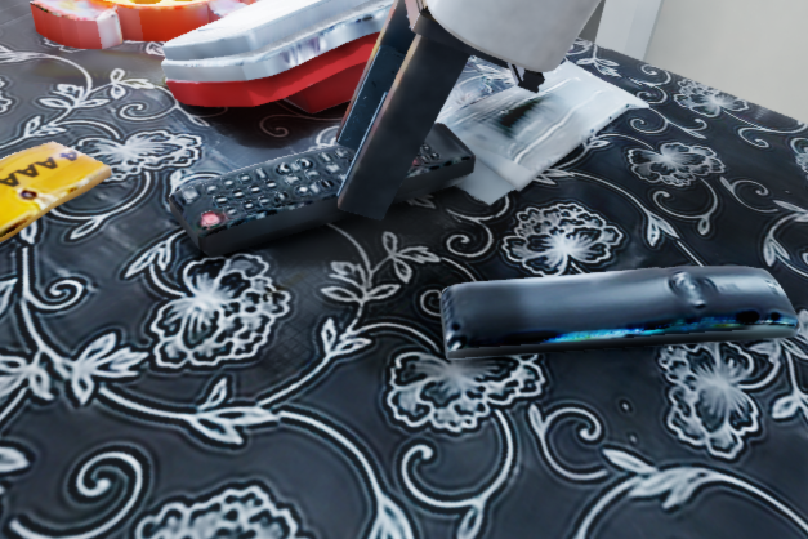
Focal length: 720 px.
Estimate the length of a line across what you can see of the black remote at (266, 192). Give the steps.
Real size ≈ 4.2 cm
Edge pixels: (258, 163), (279, 237)
Size in the image = √((279 - 258)² + (237 - 163)²) = 77 px
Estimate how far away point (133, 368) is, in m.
0.295
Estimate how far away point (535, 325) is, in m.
0.324
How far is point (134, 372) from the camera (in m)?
0.294
